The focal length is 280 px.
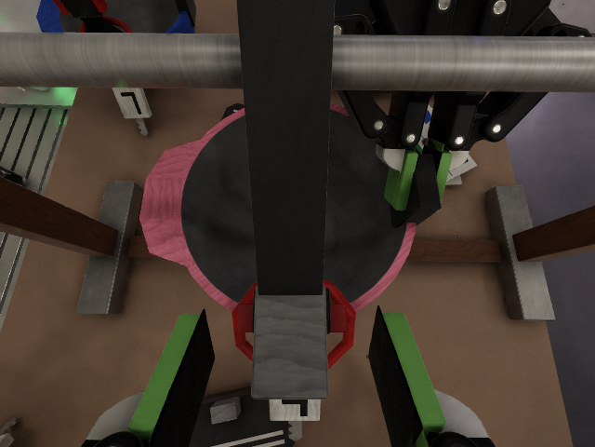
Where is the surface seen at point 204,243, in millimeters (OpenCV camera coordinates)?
(-65, 14, 200)

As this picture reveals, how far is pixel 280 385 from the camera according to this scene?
80 mm

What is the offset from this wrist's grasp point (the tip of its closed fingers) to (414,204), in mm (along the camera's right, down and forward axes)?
(68, -49, 51)

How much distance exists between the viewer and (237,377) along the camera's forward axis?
29.2 cm

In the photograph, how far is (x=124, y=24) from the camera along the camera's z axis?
0.298 metres

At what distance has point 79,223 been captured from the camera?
0.258 meters

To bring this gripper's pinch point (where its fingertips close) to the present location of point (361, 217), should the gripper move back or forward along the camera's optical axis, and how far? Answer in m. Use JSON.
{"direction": "forward", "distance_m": 0.128}

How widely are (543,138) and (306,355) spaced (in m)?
1.839

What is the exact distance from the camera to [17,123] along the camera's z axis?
529mm

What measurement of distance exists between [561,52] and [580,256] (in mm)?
1629

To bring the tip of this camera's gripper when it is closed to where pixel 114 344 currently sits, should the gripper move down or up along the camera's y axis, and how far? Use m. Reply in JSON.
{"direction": "down", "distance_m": 0.090}

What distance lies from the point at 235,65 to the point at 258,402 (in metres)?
0.272

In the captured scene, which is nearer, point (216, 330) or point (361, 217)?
point (361, 217)

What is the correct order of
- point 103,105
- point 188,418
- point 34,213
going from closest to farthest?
point 188,418
point 34,213
point 103,105

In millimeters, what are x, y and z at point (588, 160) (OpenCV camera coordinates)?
(1392, -301, 1355)

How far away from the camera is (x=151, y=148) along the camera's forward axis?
37.3cm

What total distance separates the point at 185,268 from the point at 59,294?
0.141 metres

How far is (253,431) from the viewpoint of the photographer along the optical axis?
24.8 cm

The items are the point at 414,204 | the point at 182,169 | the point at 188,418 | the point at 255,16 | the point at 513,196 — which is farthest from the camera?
the point at 513,196

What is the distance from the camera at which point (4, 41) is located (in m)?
0.076

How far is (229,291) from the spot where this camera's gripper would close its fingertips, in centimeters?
7.7

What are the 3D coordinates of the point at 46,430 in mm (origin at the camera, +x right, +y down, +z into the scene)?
(-248, 204, 279)

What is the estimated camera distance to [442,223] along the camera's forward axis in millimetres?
341

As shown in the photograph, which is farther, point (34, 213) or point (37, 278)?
point (37, 278)

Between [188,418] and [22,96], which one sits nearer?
[188,418]

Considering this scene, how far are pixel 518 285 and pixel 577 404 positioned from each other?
126.4 cm

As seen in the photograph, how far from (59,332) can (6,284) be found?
24.0 centimetres
